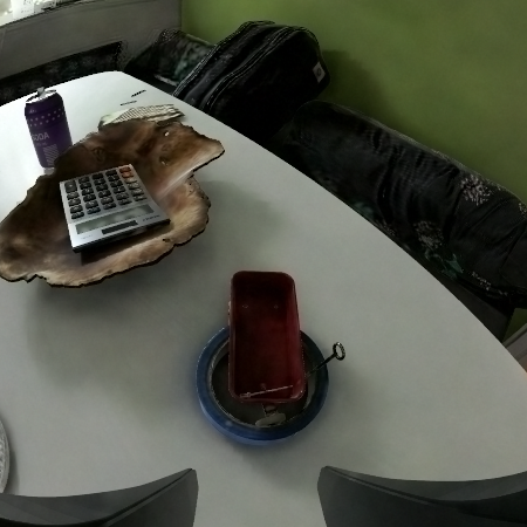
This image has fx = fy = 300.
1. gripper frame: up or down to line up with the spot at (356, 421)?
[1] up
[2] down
[2] down
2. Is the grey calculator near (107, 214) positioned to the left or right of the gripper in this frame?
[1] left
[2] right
[1] left
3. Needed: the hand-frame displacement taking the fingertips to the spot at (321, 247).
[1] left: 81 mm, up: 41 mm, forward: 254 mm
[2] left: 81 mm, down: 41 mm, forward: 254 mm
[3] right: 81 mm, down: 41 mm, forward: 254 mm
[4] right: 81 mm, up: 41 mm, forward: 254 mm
[4] right: 81 mm, up: 41 mm, forward: 254 mm
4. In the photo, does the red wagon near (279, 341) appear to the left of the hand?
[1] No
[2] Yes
[1] No
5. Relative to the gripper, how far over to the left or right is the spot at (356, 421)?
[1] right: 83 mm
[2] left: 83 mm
[1] right: 83 mm
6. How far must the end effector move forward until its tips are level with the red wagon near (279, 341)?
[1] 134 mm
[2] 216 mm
[1] 134 mm
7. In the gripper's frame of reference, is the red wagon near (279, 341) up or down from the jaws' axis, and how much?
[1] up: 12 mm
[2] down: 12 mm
[2] down: 12 mm
